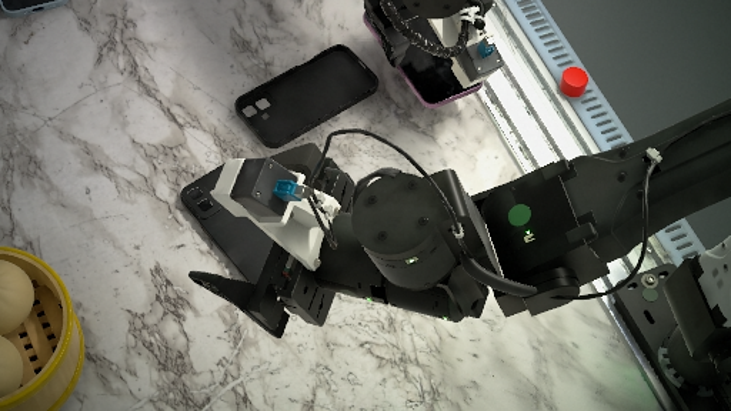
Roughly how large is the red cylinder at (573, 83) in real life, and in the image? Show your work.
Real span ≈ 3.2 cm
Endpoints: (573, 67), (573, 96)
Span in the image = 96 - 67 = 29 px
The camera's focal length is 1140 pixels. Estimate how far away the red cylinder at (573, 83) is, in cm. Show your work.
Distance from the camera = focal length × real span / span in the image = 1140 × 3.2 / 29 = 125.8 cm
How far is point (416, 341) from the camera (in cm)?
107.9
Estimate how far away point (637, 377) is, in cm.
107.1
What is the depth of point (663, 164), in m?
0.729
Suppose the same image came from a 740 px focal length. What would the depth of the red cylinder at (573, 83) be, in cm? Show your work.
Distance from the camera = focal length × real span / span in the image = 740 × 3.2 / 29 = 81.7 cm
